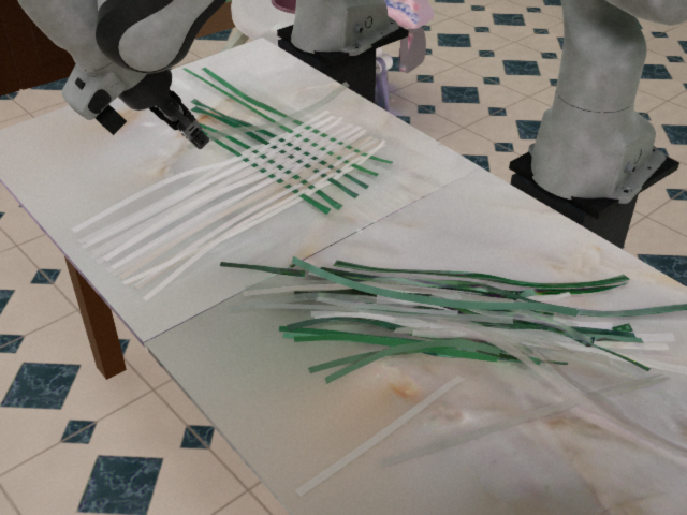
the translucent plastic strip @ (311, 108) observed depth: 1.279 meters
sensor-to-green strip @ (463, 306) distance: 1.001 meters
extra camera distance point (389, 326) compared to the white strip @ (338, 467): 0.154 meters
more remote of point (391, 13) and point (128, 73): point (391, 13)
